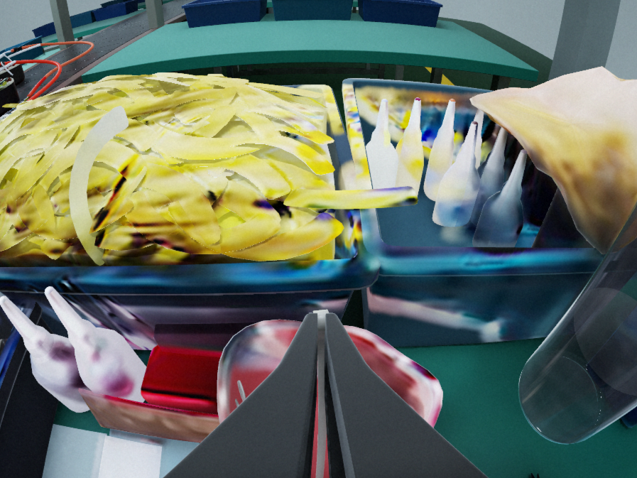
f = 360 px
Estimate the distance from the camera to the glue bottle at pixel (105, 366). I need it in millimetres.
Approx. 154 mm.

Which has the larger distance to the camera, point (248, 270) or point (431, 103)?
Point (431, 103).

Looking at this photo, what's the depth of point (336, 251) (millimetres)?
Approx. 199 mm.

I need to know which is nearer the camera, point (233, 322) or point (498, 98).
Point (233, 322).

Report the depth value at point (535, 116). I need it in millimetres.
Approx. 186 mm.

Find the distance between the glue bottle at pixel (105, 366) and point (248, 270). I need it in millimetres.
Approx. 95 mm.

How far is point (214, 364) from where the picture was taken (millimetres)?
Approx. 183 mm.

